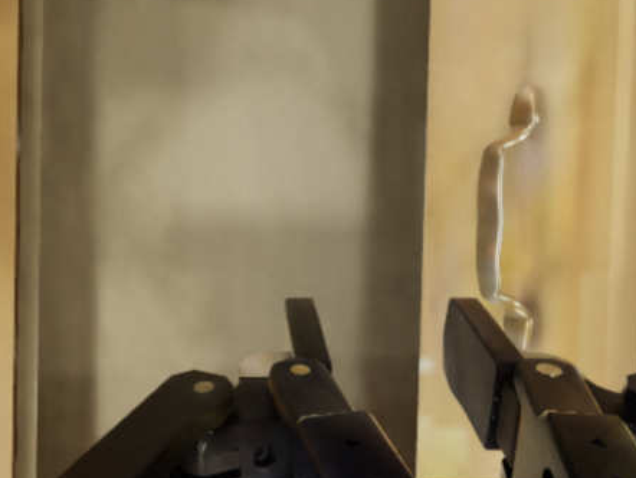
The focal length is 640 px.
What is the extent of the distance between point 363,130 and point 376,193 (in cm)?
6.2

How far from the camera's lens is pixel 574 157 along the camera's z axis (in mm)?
286

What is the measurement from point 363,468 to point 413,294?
57.3 centimetres

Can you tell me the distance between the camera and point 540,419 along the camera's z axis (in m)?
0.106

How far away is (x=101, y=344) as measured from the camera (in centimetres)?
50.2

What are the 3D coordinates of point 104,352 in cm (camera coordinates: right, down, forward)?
(-17.3, 9.1, 50.3)

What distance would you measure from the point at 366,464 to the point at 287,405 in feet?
0.081

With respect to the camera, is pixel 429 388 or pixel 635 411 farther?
pixel 429 388

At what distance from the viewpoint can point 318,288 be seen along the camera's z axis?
599 mm

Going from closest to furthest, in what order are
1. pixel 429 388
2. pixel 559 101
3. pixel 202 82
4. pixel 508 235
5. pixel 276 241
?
pixel 559 101 → pixel 508 235 → pixel 429 388 → pixel 202 82 → pixel 276 241

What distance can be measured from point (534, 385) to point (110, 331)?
1.444 feet

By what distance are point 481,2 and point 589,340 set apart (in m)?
0.178

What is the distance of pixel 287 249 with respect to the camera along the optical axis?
0.583 meters

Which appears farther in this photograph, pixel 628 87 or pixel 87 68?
pixel 87 68

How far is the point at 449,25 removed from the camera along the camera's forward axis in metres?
0.359

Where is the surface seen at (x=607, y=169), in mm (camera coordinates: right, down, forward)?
(118, -28, 272)

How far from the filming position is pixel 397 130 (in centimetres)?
64.2

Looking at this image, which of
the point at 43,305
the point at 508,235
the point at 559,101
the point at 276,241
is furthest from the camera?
the point at 276,241

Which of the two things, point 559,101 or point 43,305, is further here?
point 43,305

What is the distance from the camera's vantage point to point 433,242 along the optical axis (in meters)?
0.365

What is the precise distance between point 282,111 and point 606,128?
349mm

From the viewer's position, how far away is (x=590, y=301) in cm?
27.6

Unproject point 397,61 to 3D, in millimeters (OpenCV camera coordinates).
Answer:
(78, -175, 641)
